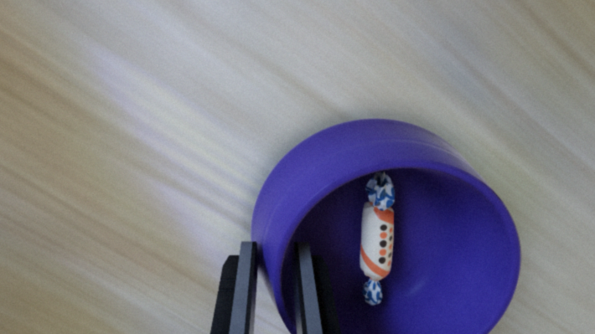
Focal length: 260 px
- Side offset from my fingertips to the candy?
A. 0.048 meters to the left
B. 0.048 meters to the right
- B.
- How far does the hand have to reach forward to get level with the candy?
- 0.014 meters
